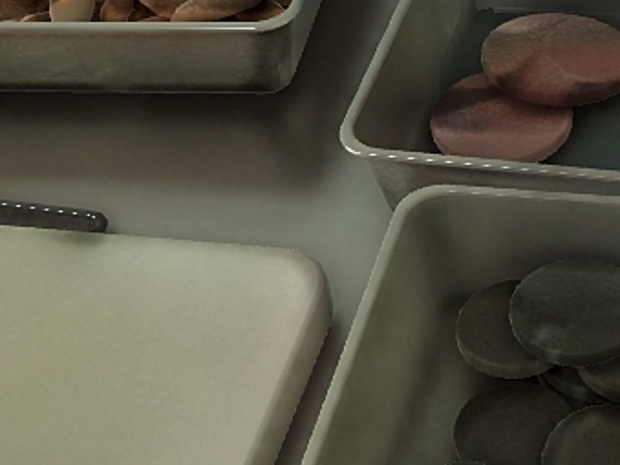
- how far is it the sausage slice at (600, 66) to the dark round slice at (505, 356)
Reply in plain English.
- 18.3 cm
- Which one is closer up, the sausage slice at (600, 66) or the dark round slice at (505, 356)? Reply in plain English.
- The closer one is the dark round slice.
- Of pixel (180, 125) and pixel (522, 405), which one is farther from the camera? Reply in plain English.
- Pixel (180, 125) sits farther back.
